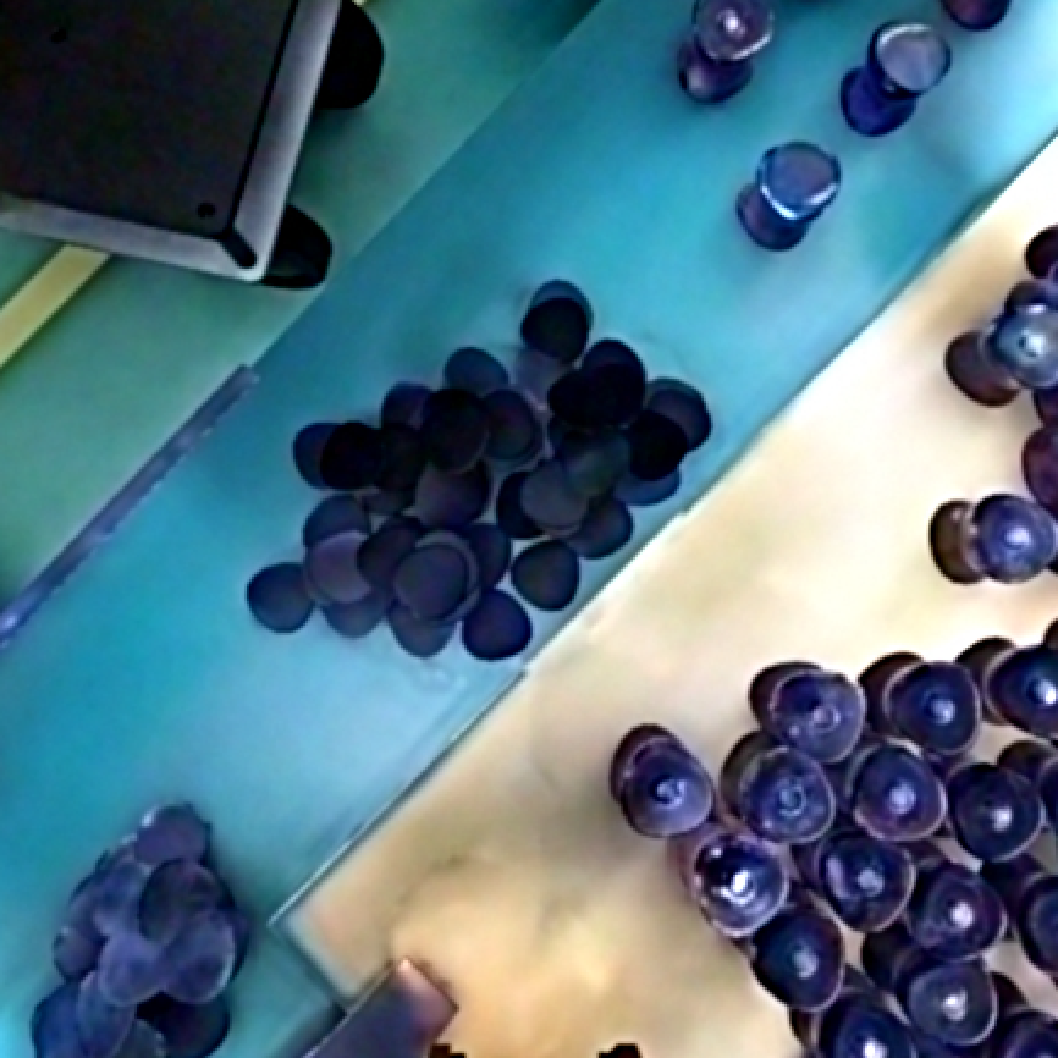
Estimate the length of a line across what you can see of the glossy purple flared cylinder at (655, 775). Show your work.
True size ≈ 2.9 cm
Edges: (630, 730), (687, 832)
Size in the image = √((687 − 630)² + (832 − 730)²) = 117 px
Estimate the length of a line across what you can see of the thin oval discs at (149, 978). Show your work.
True size ≈ 4.7 cm
Edges: (53, 949), (222, 1000)
Size in the image = √((222 − 53)² + (1000 − 949)²) = 177 px
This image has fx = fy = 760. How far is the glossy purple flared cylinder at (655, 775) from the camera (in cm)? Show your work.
Depth = focal length × true size ÷ size in the image = 760 × 2.9 ÷ 117 = 18.8 cm
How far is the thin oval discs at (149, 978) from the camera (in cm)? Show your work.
Depth = focal length × true size ÷ size in the image = 760 × 4.7 ÷ 177 = 20.2 cm
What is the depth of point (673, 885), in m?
0.20
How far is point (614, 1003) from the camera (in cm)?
19.9
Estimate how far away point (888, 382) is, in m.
0.22
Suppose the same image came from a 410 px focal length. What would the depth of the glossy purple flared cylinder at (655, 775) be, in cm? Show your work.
Depth = focal length × true size ÷ size in the image = 410 × 2.9 ÷ 117 = 10.2 cm
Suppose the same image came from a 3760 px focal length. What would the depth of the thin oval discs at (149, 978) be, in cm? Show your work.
Depth = focal length × true size ÷ size in the image = 3760 × 4.7 ÷ 177 = 99.8 cm
